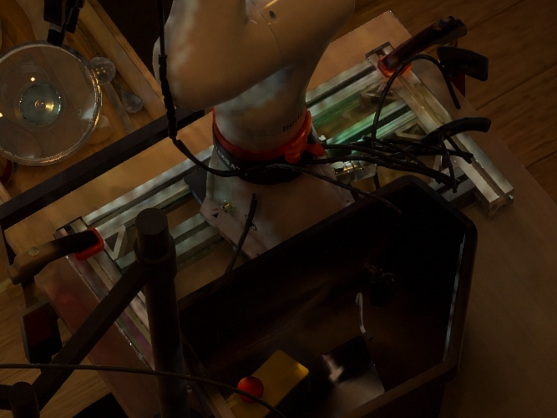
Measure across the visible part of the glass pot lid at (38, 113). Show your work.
Physical size ≈ 17.3 cm
Endpoints: (38, 40), (38, 165)
Apparent size = 165 - 40 = 125 px
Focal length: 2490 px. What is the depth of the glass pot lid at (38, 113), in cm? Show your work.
Distance = focal length × physical size / apparent size = 2490 × 17.3 / 125 = 344.6 cm
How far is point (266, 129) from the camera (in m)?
2.940
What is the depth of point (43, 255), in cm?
305.3
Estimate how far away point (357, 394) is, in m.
2.894
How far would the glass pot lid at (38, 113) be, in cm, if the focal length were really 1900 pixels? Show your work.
Distance = focal length × physical size / apparent size = 1900 × 17.3 / 125 = 263.0 cm
